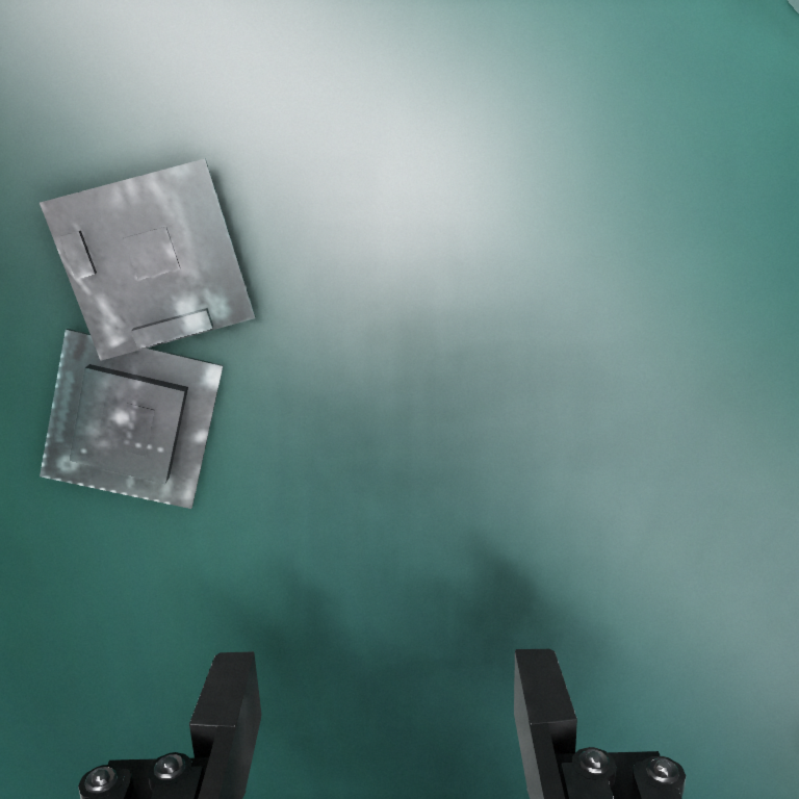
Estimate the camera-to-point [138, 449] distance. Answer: 20.8 cm.
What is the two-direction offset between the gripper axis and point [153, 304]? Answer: 5.5 cm left; 5.8 cm up.
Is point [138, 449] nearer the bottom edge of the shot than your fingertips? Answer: No.
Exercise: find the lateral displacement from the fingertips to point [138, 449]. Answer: 6.1 cm left.
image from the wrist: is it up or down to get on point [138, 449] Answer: Up.
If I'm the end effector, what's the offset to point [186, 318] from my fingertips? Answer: 4.7 cm left; 5.5 cm up; 6.3 cm forward.
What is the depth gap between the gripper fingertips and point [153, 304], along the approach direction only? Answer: 6.6 cm.
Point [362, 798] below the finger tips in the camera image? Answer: Yes.
